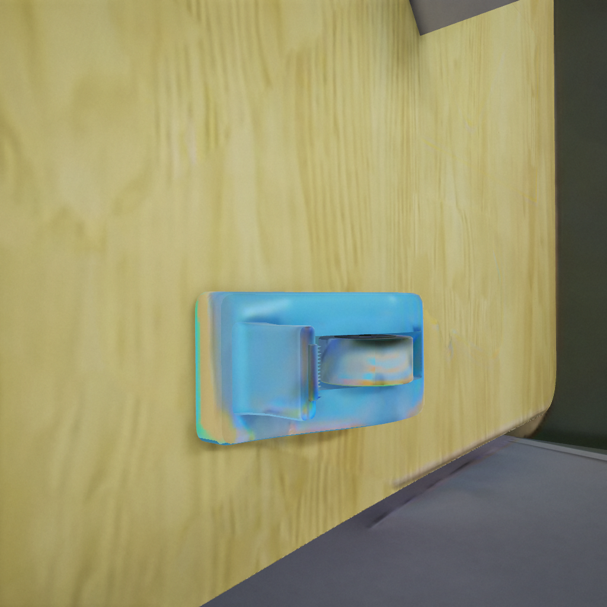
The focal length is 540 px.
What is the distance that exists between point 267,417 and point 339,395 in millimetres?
31

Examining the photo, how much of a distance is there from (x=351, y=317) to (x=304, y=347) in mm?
43

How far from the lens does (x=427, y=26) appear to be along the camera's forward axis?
1.049 feet

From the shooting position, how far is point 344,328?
0.695 feet

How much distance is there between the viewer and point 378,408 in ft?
0.717

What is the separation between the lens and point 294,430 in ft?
0.666

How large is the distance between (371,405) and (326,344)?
0.031m

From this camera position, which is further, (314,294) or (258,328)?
(314,294)

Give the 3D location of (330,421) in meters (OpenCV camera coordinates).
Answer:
(0.010, 0.046, 0.209)

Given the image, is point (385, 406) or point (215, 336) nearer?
point (215, 336)

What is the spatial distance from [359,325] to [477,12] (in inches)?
8.05

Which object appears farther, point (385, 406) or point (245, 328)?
point (385, 406)

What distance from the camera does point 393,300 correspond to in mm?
223

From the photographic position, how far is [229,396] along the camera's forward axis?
0.188 metres

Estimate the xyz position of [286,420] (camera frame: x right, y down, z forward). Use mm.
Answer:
(-7, 44, 201)

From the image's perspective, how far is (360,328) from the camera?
215mm

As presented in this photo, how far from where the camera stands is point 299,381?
0.569 ft
